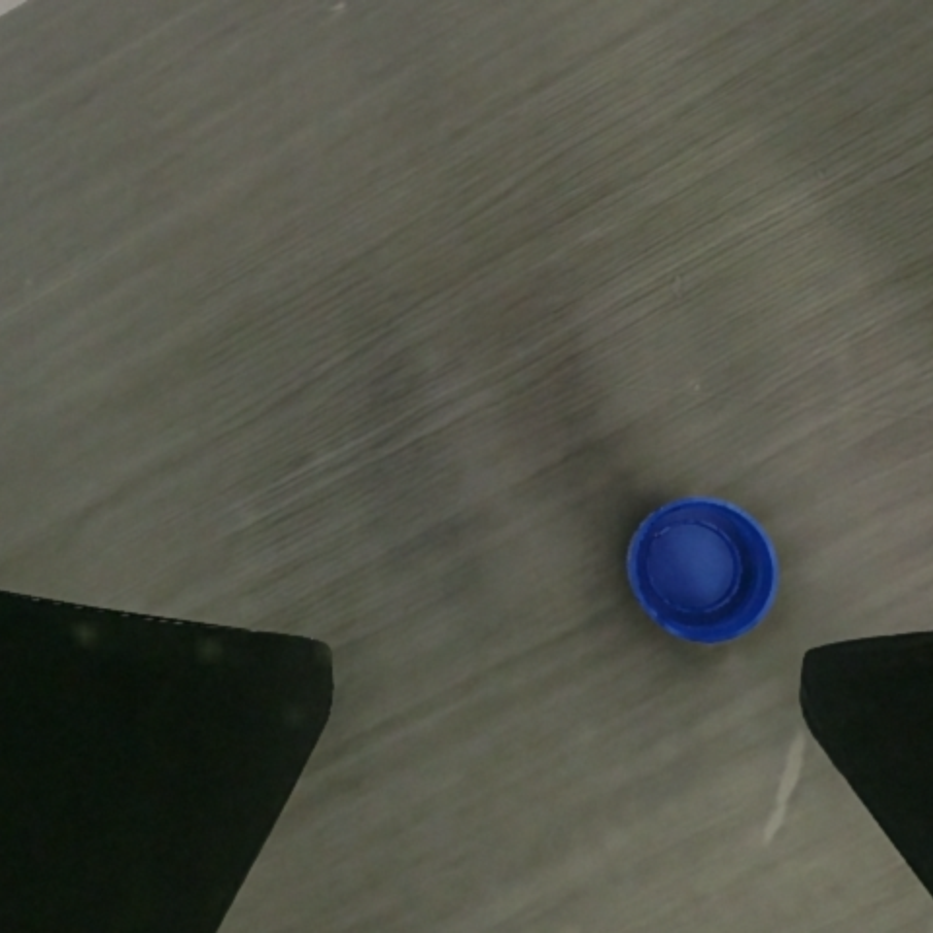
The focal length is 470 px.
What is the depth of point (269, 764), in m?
0.066
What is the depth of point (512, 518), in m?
0.122
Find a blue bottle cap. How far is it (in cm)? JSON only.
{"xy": [698, 576], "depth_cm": 11.3}
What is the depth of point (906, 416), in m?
0.115
